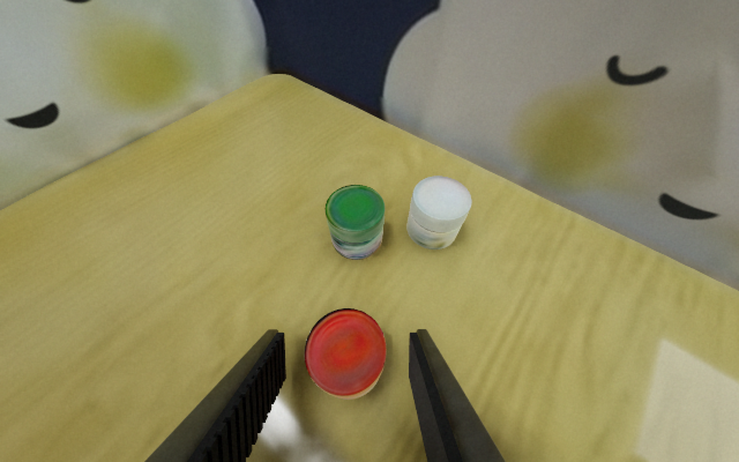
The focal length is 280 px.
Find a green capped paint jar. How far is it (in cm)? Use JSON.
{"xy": [359, 252], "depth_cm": 16.2}
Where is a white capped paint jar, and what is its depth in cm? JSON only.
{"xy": [428, 237], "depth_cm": 16.4}
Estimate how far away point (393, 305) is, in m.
0.155
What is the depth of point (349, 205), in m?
0.153
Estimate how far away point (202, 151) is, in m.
0.226
